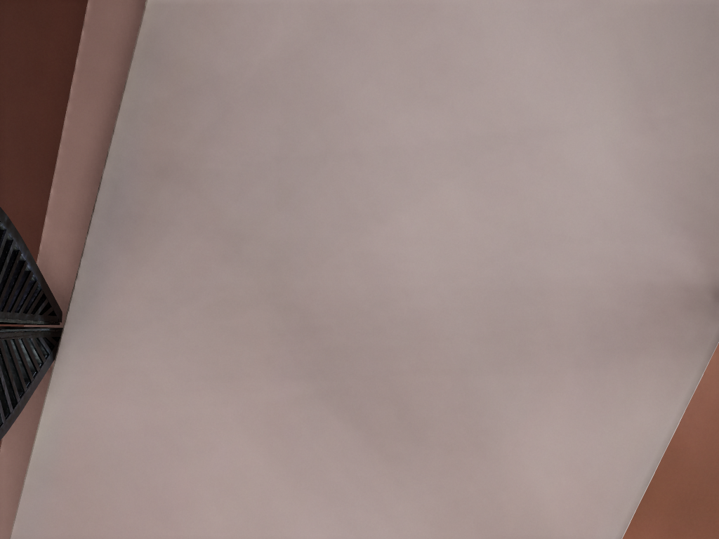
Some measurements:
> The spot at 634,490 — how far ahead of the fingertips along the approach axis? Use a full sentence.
The gripper's remaining advance to be level with the spot at 634,490 is 1 inch.
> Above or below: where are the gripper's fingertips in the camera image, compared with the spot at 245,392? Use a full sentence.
In the camera image, the gripper's fingertips are above the spot at 245,392.
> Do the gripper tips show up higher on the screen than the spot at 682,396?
Yes.
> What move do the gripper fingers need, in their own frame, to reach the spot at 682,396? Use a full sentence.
The displacement from the fingertips to the spot at 682,396 in the end-effector frame is 6 inches to the right, 1 inch down and 1 inch forward.
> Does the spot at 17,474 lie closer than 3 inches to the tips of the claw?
Yes
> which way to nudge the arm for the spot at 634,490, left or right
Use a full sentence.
To grasp the spot at 634,490, the jaws have to slide right.
